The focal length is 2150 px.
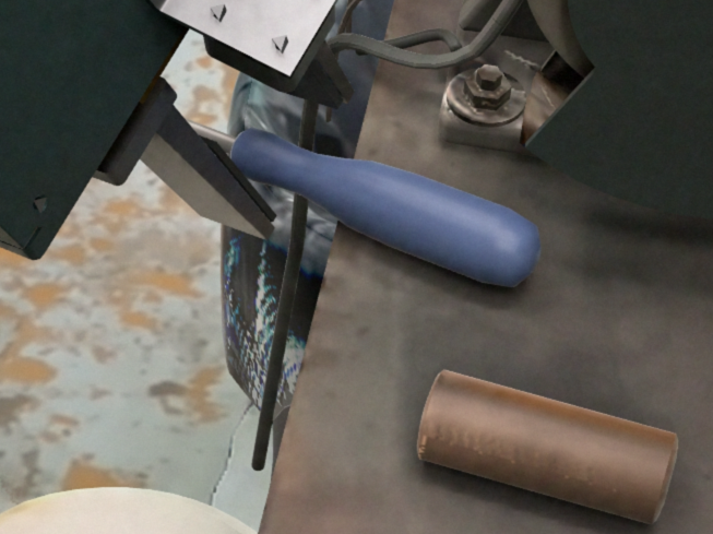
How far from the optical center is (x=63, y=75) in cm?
47.0

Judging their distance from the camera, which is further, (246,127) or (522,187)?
(246,127)

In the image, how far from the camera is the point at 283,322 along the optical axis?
2.349ft

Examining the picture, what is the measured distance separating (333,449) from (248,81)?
2.256 ft

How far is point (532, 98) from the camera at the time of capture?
551 millimetres

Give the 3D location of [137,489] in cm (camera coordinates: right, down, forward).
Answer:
(-14.4, 14.6, 140.6)

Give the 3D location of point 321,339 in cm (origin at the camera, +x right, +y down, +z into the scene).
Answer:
(-0.9, 1.8, 54.8)

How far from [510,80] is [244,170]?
0.080 metres

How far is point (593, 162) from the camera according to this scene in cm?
53.5

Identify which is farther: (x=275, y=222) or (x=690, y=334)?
(x=275, y=222)

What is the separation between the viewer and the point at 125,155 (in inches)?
19.68

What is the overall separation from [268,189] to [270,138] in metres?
0.559

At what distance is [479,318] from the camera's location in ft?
1.822

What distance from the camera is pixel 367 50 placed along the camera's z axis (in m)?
0.610

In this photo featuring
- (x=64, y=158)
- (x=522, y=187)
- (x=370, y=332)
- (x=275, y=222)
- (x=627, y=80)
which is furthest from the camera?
(x=275, y=222)

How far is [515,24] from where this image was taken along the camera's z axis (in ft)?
1.991

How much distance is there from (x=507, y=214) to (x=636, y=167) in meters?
0.036
